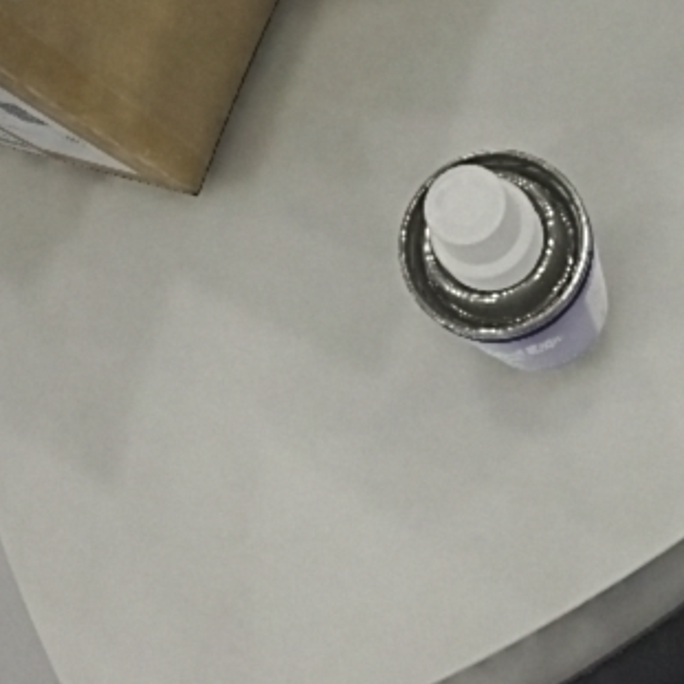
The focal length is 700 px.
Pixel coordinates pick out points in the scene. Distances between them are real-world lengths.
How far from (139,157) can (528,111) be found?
0.513 feet

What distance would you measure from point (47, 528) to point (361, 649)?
0.17 meters

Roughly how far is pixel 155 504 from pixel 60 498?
6.0 centimetres

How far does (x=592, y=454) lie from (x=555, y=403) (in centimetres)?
2.2

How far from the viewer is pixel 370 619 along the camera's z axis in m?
0.25

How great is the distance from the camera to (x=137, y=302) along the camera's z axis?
1.023 ft

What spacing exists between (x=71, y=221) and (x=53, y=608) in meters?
0.19

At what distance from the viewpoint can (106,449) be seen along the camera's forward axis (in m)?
0.31

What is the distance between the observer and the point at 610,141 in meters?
0.23

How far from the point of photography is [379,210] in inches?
10.59

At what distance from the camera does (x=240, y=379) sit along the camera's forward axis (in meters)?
0.28

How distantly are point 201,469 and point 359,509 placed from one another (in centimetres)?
7.2

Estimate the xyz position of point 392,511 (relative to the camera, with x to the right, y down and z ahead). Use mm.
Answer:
(17, 62, 251)

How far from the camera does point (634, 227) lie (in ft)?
0.75

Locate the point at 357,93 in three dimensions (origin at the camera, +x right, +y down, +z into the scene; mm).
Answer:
(5, -105, 281)

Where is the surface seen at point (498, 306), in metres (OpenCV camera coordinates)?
(0.036, -0.008, 0.156)

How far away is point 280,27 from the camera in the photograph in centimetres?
30.4

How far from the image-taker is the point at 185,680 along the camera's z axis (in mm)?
277
